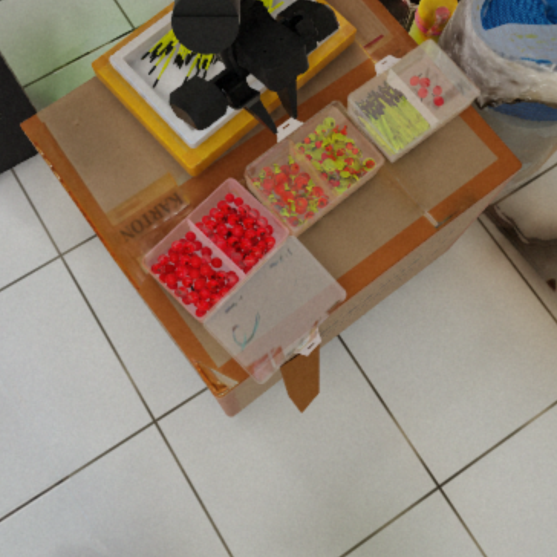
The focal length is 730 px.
[request] Figure out whether the clear bead box near (262, 338) or the spot at pixel (282, 462) is nearer the camera.
[reply] the clear bead box near (262, 338)
[request] Could you estimate how far the spot at pixel (14, 118) is from the camera?
[reply] 1.079 metres
[request] Depth of the tray near (152, 114) from the viewer?
[reply] 0.823 metres
[request] What depth does the camera see the spot at pixel (9, 484) at?
[reply] 1.085 metres
[request] Find the depth of the spot at pixel (263, 519).
[reply] 1.083 metres
[request] The spot at pixel (11, 309) is how far from the camera?
[reply] 1.144 metres
[request] Give the depth of the spot at pixel (72, 438) relative to the camera.
[reply] 1.102 metres
[request] Looking at this photo, what's the depth of the spot at pixel (450, 297)?
[reply] 1.167 metres
